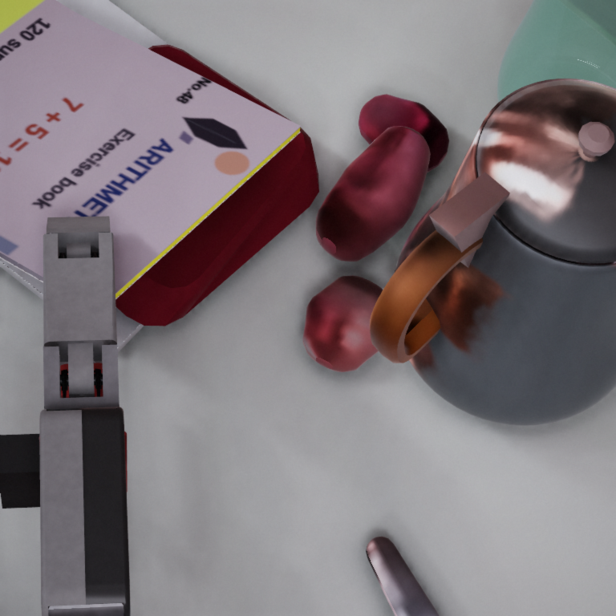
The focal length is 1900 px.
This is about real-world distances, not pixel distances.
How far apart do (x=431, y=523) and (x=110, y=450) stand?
29.4 centimetres

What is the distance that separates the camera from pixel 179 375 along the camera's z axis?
117.5cm

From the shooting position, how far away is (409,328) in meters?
1.127

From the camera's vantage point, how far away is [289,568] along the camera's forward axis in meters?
1.127

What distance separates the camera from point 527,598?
1.136m

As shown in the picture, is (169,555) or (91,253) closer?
(91,253)

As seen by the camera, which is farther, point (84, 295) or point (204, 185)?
point (204, 185)

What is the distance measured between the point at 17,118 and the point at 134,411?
19.1 centimetres

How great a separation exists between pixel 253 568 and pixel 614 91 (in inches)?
13.69

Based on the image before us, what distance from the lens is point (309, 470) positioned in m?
1.157

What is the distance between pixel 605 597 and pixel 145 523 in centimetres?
27.9

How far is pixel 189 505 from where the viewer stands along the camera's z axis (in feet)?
3.733

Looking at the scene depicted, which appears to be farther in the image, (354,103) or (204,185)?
(354,103)

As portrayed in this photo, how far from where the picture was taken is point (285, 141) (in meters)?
1.139

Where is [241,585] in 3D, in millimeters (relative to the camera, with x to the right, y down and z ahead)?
(-39, 163, 1119)

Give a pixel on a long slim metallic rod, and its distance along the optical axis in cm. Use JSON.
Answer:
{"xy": [405, 600], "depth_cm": 110.4}

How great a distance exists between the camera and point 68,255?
1.003m

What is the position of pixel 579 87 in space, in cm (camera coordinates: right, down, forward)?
(15.3, -12.4, 107.1)
